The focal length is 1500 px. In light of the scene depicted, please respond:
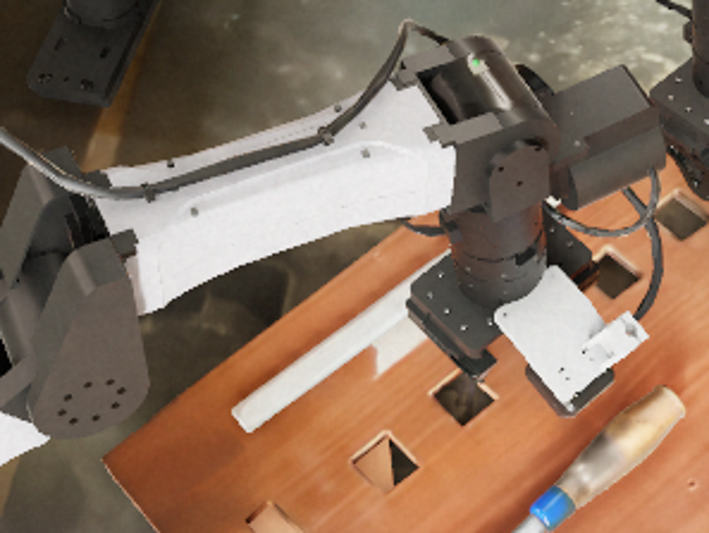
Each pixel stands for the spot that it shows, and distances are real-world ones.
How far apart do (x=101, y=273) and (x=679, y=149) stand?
458 mm

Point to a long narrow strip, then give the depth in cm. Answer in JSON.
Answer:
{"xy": [316, 362], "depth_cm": 103.2}

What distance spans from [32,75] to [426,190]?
21.15 inches

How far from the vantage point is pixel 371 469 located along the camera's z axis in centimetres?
100.1

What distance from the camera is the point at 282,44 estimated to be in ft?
4.07

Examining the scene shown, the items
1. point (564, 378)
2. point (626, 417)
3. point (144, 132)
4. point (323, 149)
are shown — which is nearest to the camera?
point (323, 149)

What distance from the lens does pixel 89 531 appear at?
3.306 ft

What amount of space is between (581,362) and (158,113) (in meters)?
0.46

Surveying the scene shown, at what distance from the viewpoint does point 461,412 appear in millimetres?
1038

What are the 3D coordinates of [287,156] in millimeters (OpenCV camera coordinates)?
(-34, -55, 753)

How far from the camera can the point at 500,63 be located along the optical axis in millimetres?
799

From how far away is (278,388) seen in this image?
3.356ft

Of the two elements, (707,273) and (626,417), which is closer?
(626,417)

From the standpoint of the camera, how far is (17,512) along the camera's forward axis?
102.0cm

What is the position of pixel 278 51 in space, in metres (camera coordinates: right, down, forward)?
(-0.063, -0.177, 1.238)

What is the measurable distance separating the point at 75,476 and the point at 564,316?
14.26 inches

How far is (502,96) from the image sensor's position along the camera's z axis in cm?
77.9

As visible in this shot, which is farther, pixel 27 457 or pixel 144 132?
pixel 144 132
